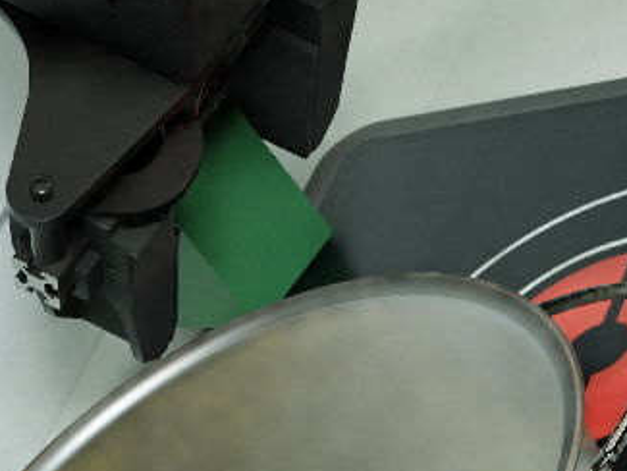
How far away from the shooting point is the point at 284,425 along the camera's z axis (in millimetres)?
795

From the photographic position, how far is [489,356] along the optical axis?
0.768m

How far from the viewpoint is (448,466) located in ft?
2.606

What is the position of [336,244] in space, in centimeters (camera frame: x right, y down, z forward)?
(0.4, 0.2, 89.5)

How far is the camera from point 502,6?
942 millimetres

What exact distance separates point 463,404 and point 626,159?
0.102 m

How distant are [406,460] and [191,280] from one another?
0.103 m

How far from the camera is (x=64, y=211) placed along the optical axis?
2.633 ft

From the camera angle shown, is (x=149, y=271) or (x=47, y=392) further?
(x=47, y=392)

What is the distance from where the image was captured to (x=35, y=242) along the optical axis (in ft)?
2.668

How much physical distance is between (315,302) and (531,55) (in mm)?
154

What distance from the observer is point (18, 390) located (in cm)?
89.5

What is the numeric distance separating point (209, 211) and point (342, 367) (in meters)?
0.098

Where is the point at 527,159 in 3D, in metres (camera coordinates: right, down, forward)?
(0.041, -0.014, 0.885)

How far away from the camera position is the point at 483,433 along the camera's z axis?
78.5 centimetres

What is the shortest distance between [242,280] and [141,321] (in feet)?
0.152

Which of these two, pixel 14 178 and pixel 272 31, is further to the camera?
pixel 272 31

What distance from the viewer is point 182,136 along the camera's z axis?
0.823 m

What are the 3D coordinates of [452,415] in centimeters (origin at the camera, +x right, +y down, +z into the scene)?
(2.3, 3.0, 78.6)

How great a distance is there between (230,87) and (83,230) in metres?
0.071
